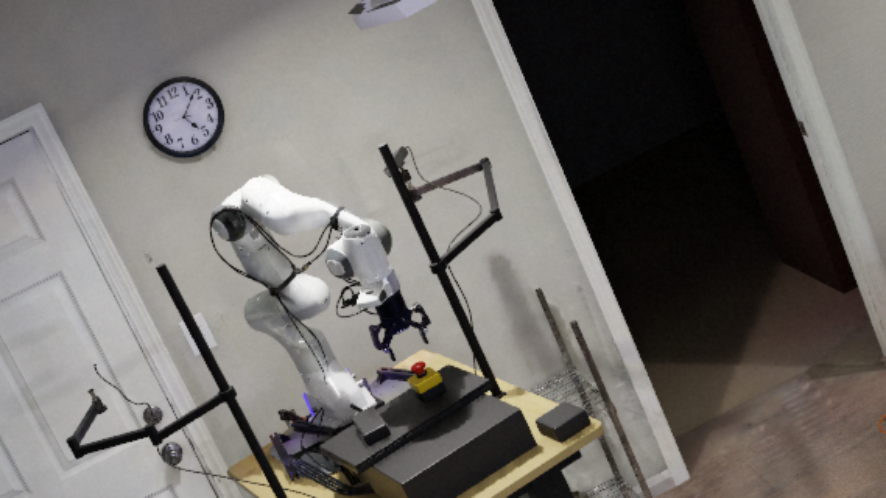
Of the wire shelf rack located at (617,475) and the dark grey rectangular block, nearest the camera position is the dark grey rectangular block.
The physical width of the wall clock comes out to 0.8 feet.
